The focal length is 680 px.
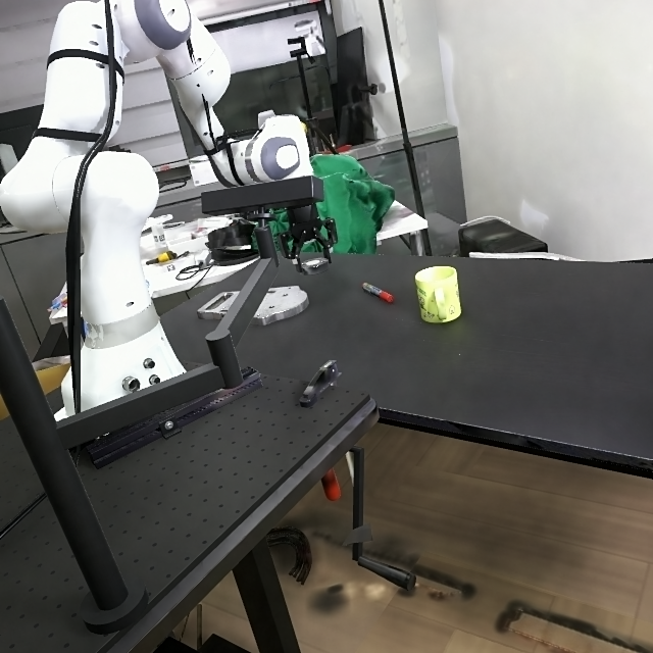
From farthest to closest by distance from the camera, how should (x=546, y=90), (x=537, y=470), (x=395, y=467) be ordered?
(x=546, y=90), (x=395, y=467), (x=537, y=470)

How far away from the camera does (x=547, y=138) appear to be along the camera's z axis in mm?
2512

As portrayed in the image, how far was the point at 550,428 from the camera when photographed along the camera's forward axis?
1.015 meters

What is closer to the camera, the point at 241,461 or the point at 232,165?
the point at 241,461

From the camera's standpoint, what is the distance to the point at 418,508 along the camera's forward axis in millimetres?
2043

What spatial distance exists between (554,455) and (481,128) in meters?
2.320

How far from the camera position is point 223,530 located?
0.836 meters

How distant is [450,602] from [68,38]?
1497mm

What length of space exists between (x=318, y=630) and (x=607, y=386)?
3.378ft

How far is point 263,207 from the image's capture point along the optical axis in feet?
2.977

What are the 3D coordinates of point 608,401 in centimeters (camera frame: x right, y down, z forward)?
(43.8, 11.6, 104.7)

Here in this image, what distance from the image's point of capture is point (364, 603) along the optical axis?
1755mm

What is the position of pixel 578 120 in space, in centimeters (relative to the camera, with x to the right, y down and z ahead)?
(85.2, -69.7, 228.8)

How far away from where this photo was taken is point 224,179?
4.806ft

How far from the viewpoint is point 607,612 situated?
62.53 inches

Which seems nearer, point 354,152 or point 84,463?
point 84,463

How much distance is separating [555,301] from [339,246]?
86.2cm
